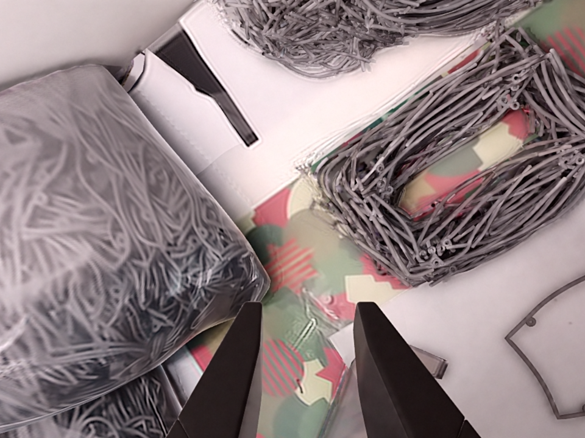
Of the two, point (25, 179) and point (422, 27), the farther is point (422, 27).
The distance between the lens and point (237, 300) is 0.296 m.
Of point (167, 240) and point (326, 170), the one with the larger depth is point (326, 170).
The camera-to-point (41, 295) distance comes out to 0.224 m.
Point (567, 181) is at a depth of 0.278 m.
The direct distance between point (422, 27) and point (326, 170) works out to 0.103 m.
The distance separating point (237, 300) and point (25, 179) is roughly 0.135 m.
